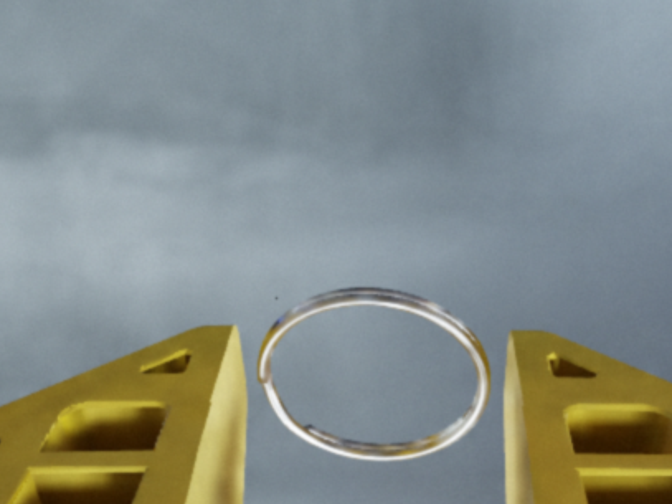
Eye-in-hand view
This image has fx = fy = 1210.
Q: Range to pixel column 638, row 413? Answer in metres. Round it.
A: 0.12m
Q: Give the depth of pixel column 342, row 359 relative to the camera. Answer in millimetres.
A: 195mm
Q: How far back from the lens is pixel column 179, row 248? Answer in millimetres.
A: 178mm
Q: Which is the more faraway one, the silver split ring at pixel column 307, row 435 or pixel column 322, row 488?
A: pixel column 322, row 488
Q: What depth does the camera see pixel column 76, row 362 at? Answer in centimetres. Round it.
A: 20cm
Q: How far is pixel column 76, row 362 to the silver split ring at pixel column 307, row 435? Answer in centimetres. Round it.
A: 6cm
